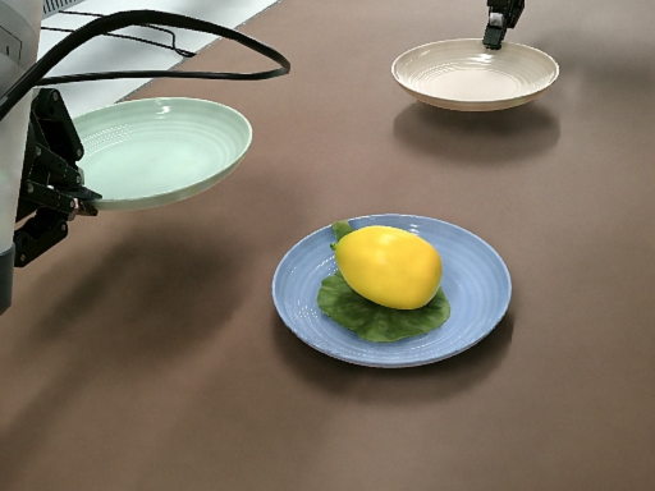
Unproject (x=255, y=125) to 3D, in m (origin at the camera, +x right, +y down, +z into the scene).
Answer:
(-0.094, -0.155, 0.913)

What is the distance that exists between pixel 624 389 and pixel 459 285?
0.158m

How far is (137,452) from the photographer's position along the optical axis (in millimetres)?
493

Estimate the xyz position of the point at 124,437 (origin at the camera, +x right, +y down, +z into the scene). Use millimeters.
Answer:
(-145, 138, 504)

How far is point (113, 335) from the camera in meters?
0.595

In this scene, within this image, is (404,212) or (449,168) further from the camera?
(449,168)

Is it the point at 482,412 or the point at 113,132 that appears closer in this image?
the point at 482,412

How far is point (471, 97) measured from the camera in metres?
0.841

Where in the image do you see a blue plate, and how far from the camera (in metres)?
(472, 283), 0.610 metres

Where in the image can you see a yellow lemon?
[381,261]

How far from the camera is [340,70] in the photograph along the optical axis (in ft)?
3.441

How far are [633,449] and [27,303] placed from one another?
20.19 inches

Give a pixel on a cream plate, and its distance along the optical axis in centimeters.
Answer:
(473, 90), 85.9 centimeters

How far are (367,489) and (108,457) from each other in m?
0.183

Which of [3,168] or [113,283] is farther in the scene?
[113,283]

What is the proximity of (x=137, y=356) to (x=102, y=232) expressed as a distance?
0.664 ft

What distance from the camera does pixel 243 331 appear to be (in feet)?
1.933

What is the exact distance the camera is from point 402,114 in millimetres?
913

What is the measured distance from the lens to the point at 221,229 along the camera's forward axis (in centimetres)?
71.8

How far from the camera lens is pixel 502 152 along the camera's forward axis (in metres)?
0.813
